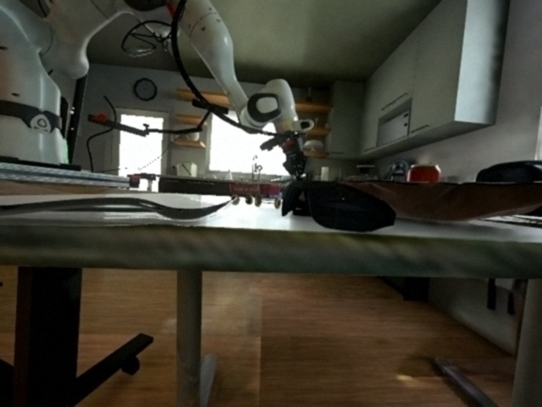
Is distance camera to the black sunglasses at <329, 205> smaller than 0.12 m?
No.
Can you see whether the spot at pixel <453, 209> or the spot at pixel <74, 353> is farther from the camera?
The spot at pixel <74, 353>.
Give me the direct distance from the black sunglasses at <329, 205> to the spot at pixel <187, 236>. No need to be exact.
0.12 m.
